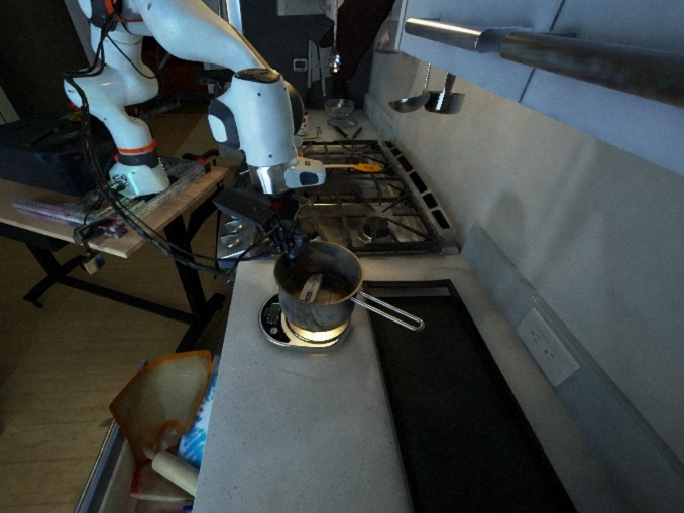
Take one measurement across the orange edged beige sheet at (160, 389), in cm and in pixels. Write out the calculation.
Actual span ≈ 28.1 cm
Edges: (145, 366), (187, 432)
Span in the image = √((187 − 145)² + (432 − 366)²) = 78 px
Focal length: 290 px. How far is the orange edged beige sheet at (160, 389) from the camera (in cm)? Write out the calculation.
Distance from the camera = focal length × actual span ÷ span in the image = 290 × 28.1 ÷ 78 = 104.5 cm
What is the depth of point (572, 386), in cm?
51.0
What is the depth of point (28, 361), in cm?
151.6
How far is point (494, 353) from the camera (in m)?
0.607
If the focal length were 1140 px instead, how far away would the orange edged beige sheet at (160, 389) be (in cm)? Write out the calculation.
Distance from the camera = focal length × actual span ÷ span in the image = 1140 × 28.1 ÷ 78 = 410.7 cm
